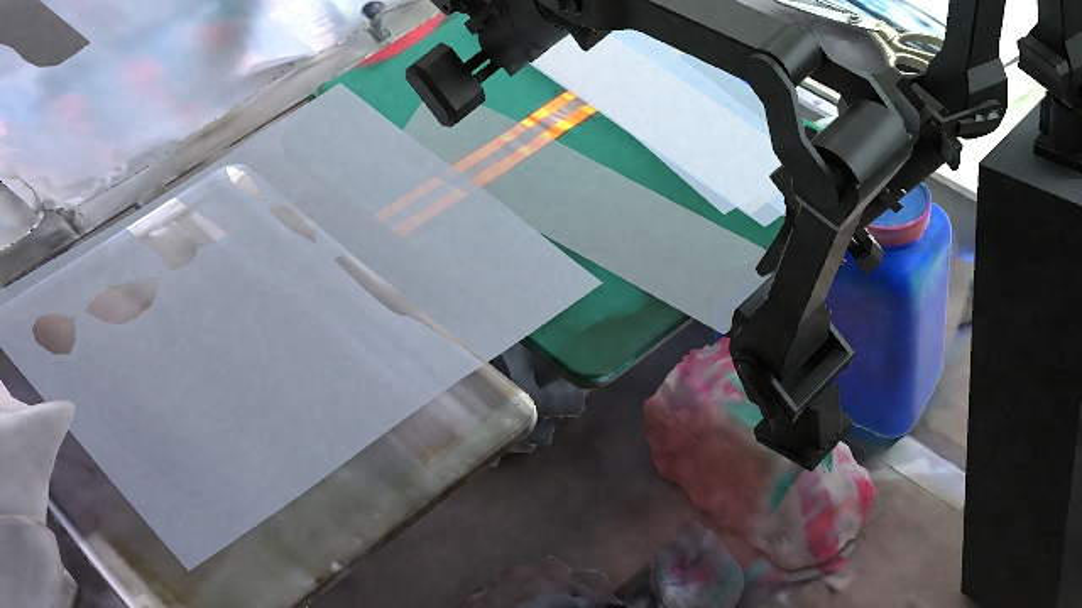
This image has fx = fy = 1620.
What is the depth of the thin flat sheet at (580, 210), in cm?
172.9
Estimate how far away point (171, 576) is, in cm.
146.0
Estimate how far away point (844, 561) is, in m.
2.288
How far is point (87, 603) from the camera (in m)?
2.112
